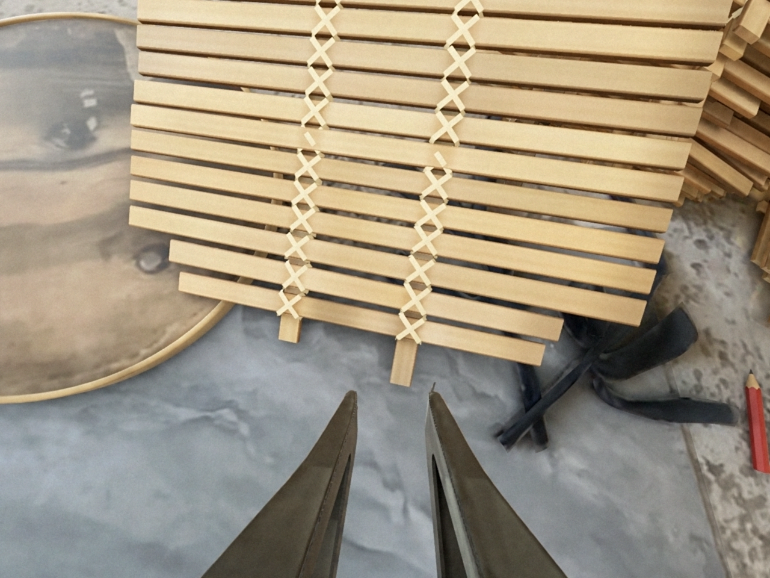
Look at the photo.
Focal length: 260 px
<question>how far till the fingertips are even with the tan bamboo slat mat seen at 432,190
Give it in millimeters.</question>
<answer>That'd be 95 mm.</answer>
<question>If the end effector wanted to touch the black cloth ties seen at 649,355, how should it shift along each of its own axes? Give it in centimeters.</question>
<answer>You'd move 20.5 cm to the right, 6.2 cm down and 10.0 cm forward.</answer>
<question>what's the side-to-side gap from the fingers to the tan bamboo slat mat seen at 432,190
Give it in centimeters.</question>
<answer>My estimate is 1.9 cm to the right.</answer>
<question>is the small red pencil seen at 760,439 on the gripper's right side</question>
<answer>Yes.</answer>
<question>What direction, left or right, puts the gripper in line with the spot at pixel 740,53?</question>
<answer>Hmm, right.</answer>
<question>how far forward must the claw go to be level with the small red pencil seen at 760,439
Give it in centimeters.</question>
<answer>7.3 cm from the fingertips.</answer>
